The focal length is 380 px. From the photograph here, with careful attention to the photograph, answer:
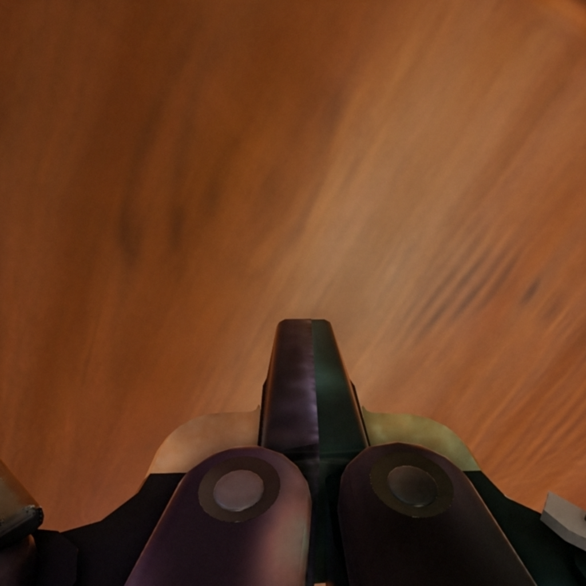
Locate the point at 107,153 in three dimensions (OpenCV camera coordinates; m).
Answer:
(-0.050, -0.038, 0.103)

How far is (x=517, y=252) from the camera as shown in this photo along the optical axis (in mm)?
112

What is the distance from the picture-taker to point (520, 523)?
35 millimetres

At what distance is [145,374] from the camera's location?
125 millimetres

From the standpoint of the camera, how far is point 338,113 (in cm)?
10.0

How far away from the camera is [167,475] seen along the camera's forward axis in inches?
1.58

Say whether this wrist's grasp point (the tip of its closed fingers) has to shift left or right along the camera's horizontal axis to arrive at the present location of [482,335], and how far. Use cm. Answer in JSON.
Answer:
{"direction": "right", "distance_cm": 5.8}

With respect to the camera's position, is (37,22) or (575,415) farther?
(575,415)

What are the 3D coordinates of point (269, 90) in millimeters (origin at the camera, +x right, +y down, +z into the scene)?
(-6, -52, 98)

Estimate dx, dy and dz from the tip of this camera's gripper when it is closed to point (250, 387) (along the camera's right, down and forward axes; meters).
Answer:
(-0.016, 0.016, 0.048)

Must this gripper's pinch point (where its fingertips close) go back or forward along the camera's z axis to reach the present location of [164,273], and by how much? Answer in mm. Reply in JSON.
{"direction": "forward", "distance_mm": 35}

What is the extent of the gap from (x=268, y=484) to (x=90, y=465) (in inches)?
5.32

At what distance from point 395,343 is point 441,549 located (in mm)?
98

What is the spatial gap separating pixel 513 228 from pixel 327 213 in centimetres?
5.4

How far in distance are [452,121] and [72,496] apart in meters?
0.179

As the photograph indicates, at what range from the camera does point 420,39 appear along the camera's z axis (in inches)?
3.71

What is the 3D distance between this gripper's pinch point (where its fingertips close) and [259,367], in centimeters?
4.9

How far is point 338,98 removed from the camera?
0.324 feet

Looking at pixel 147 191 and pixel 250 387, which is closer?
pixel 147 191

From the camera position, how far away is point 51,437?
13.3cm

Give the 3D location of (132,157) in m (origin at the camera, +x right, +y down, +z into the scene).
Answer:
(-0.044, -0.037, 0.103)

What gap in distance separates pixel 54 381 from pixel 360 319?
10.3 centimetres

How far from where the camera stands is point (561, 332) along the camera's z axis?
12.1 centimetres

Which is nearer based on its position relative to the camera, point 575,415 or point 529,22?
point 529,22

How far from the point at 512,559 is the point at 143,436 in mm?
131
